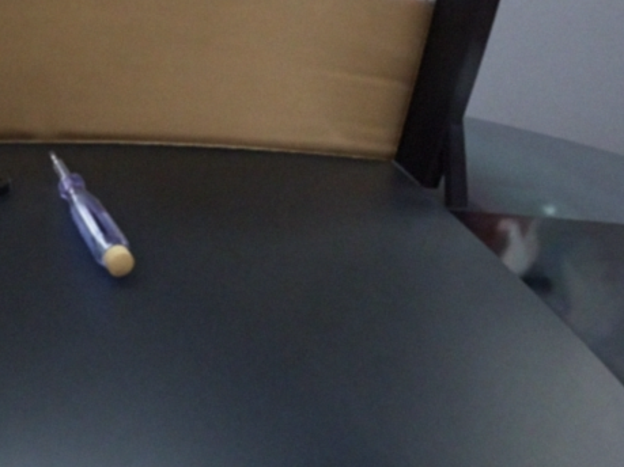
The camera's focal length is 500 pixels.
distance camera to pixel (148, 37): 296 millimetres
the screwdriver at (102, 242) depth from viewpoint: 193 millimetres
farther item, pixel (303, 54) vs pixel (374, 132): pixel (374, 132)
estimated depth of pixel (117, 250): 191 millimetres
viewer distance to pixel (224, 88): 334 millimetres
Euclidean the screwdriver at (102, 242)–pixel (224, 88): 177 millimetres
